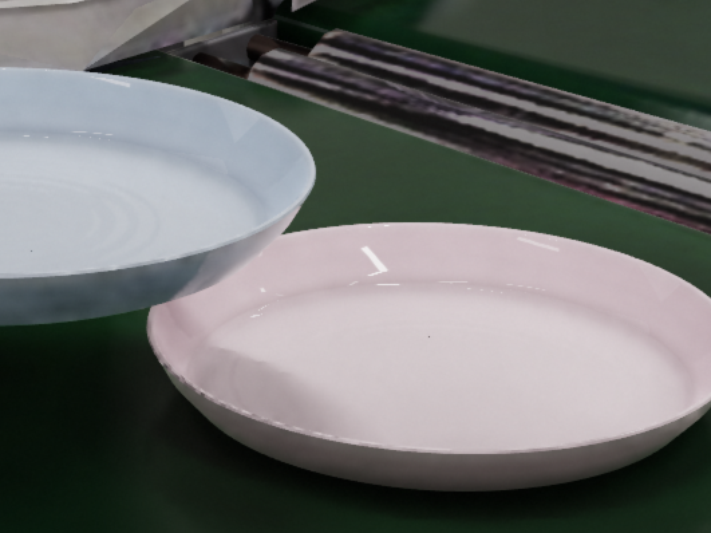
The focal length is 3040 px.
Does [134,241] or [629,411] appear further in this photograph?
[629,411]

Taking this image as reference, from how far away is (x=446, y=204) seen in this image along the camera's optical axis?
3.560ft

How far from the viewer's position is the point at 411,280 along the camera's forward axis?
99.8 cm

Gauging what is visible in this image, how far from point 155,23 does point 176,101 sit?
313mm

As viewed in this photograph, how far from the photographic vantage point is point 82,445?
88.5cm

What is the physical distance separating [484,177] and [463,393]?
20.7 cm

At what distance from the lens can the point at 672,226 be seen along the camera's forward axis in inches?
42.18

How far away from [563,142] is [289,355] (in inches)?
9.64

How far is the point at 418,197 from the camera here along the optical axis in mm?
1090

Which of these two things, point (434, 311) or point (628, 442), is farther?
point (434, 311)

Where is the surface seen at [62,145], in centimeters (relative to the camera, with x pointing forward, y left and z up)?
(91.2, 8.8, 3.6)

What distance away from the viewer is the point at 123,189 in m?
0.875

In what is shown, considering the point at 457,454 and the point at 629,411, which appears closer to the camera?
the point at 457,454

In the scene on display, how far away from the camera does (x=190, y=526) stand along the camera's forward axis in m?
0.838

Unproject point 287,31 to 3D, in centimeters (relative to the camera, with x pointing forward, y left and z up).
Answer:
(131.5, 3.0, 10.2)

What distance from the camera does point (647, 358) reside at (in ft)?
3.119

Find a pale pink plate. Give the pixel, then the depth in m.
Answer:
(421,306), 0.984 m

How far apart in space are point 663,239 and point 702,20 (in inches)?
10.70
